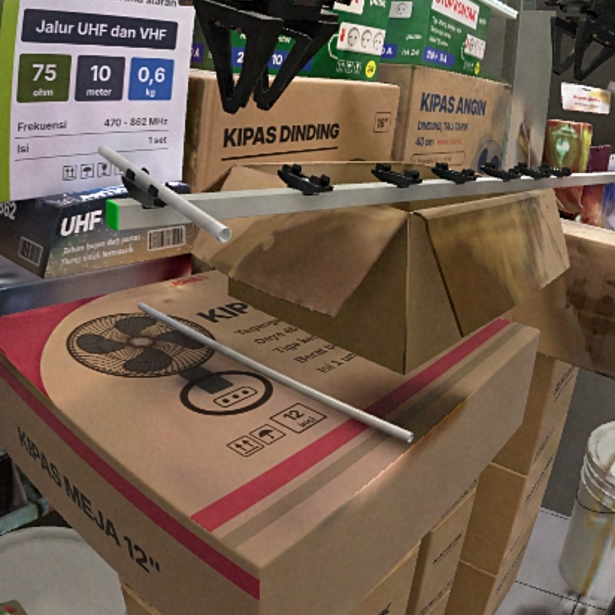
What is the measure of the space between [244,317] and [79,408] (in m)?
0.22

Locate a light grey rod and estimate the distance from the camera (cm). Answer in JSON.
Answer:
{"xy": [193, 335], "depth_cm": 49.6}

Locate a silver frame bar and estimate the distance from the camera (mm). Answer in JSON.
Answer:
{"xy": [329, 196], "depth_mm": 400}

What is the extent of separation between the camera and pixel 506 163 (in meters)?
1.33

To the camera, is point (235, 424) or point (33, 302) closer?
point (235, 424)

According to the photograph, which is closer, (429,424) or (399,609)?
(429,424)

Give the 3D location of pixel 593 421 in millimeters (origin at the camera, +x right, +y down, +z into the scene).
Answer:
(725, 316, 1349)

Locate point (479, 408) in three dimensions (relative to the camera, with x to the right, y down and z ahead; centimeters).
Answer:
(14.6, 8.9, 47.7)

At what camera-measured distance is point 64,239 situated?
49.0cm

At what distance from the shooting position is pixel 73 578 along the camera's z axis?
31.51 inches

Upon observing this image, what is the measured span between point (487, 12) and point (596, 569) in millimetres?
1278

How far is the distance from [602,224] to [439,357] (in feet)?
3.04

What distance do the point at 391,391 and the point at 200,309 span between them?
0.22m

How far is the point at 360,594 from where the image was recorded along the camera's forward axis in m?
0.38

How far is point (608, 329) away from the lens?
0.72m

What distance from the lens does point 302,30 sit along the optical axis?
1.182 ft

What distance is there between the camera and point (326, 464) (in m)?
0.35

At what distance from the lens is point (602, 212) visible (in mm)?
1211

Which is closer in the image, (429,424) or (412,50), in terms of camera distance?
(429,424)
